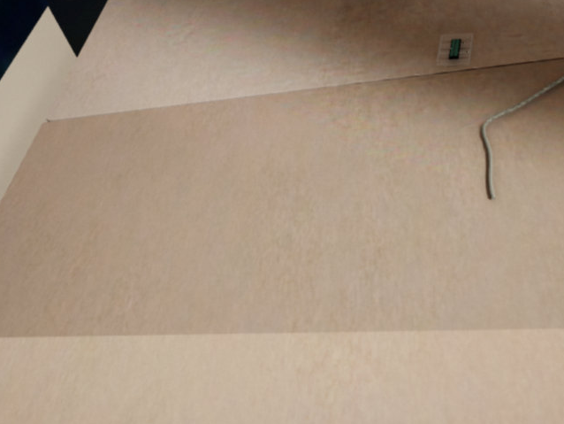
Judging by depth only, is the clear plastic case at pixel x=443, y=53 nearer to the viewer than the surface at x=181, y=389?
no

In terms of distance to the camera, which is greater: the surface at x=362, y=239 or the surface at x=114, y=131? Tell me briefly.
The farther one is the surface at x=114, y=131.

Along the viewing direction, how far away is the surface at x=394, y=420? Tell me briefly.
Maybe 54.6 cm.

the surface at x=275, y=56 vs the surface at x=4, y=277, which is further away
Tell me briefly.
It would be the surface at x=275, y=56.

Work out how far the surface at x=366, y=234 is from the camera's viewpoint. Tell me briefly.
Depth: 68.8 cm.

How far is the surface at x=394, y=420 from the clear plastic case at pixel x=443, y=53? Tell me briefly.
approx 50.3 cm

